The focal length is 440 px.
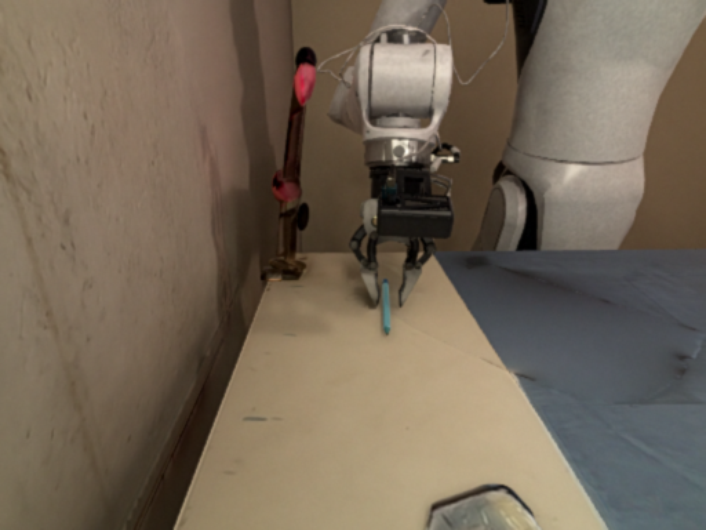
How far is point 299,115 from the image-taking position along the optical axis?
0.523 m

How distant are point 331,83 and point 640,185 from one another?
1.745 metres

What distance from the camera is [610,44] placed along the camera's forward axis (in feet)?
2.033

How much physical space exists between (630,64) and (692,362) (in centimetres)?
44.9

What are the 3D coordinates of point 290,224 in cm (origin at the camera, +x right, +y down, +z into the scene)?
(-8.1, -5.3, 56.9)

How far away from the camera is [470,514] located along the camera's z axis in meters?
0.264

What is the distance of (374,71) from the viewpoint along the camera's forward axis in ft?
1.490

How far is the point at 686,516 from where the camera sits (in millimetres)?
264

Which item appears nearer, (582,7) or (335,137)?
(582,7)

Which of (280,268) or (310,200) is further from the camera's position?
(310,200)

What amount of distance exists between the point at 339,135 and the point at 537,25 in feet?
5.525

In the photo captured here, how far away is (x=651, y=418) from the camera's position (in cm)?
34.3

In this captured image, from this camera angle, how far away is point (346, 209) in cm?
241.6

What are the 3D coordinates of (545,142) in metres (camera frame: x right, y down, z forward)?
(0.316, -0.200, 0.719)

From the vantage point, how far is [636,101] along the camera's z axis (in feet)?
2.171

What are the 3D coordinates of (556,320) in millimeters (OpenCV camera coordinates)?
(226, 62, 488)

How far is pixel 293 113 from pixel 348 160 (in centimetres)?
183.5

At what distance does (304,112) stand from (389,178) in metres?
0.220

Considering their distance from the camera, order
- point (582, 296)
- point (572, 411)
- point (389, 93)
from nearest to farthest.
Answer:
point (572, 411)
point (389, 93)
point (582, 296)

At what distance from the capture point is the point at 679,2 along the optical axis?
583mm

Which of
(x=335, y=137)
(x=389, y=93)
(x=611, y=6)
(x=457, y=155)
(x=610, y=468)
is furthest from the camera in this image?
(x=335, y=137)

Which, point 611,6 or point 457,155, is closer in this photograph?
point 457,155

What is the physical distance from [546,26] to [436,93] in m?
0.312
